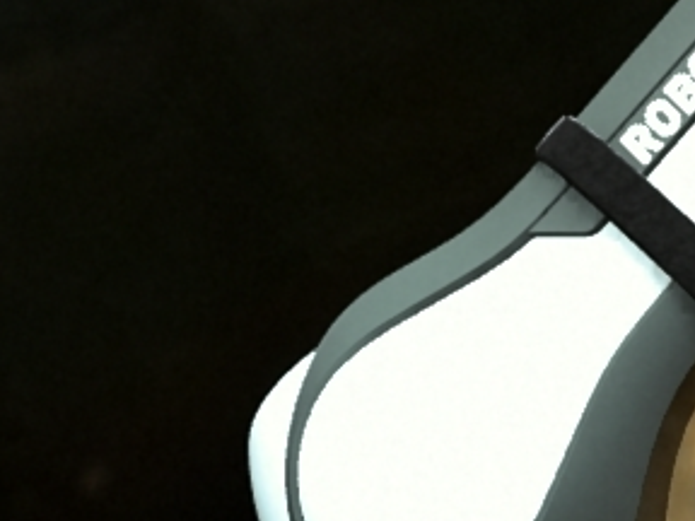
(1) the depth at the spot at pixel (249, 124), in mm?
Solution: 894 mm
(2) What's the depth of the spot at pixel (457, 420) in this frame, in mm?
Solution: 386 mm
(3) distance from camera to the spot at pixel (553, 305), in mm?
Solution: 384 mm
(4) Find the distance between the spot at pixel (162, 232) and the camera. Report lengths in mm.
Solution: 902 mm
